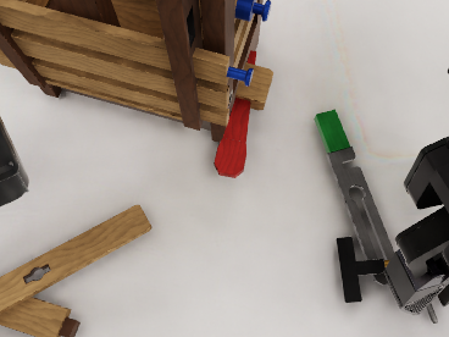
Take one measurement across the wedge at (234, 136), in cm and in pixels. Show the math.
True span ≈ 6.2 cm
Edges: (226, 176), (242, 98)
Span in pixels = sqrt((242 - 226)^2 + (176 - 98)^2) = 80 px
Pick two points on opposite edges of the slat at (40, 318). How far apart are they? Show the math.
True span ≈ 4.8 cm
Edges: (11, 308), (76, 330)
Span in pixels = sqrt((76 - 11)^2 + (330 - 308)^2) = 69 px
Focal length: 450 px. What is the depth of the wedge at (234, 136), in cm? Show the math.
Distance = focal length * true span / span in pixels = 450 * 6.2 / 80 = 34.9 cm
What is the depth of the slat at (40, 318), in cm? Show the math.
Distance = focal length * true span / span in pixels = 450 * 4.8 / 69 = 31.3 cm
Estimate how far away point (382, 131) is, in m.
0.384
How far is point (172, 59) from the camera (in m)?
0.237
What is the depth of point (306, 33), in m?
0.418
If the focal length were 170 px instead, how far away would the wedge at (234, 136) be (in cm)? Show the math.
Distance = focal length * true span / span in pixels = 170 * 6.2 / 80 = 13.2 cm
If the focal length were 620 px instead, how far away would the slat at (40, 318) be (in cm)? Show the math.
Distance = focal length * true span / span in pixels = 620 * 4.8 / 69 = 43.1 cm
